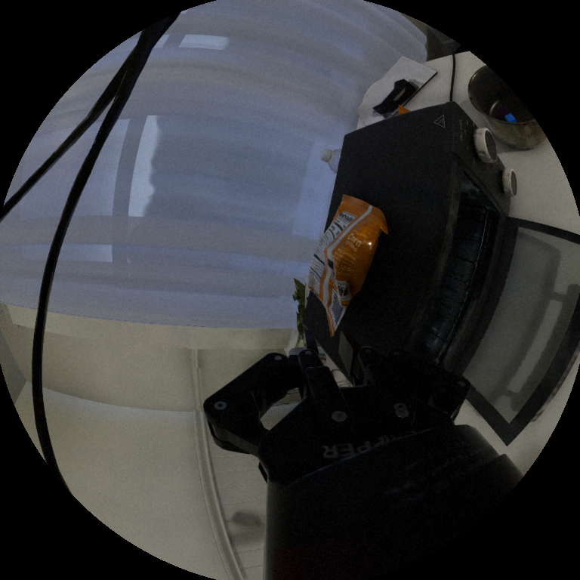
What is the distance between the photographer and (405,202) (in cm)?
17.7

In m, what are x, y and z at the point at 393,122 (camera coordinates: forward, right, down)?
(0.175, 0.129, -0.209)

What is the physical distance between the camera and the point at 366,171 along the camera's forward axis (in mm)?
229

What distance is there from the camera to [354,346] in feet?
0.433

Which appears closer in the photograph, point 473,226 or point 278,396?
point 278,396

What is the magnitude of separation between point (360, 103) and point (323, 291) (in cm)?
71.6

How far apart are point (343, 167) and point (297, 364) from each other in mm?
295

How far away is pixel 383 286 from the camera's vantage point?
8.15 inches

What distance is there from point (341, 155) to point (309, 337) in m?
0.296

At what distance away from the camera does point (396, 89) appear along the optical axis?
308 millimetres

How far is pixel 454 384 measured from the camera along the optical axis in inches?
2.91

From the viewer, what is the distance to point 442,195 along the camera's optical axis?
136 mm

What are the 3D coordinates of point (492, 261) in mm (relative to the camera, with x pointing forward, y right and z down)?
(186, 282, -39)

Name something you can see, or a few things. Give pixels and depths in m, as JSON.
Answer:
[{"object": "orange snack pack", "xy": [336, 258], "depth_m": 0.202}]

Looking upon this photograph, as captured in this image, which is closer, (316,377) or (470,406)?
(316,377)

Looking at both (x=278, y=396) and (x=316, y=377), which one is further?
(x=278, y=396)

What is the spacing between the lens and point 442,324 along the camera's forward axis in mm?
271

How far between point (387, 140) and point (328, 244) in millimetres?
160
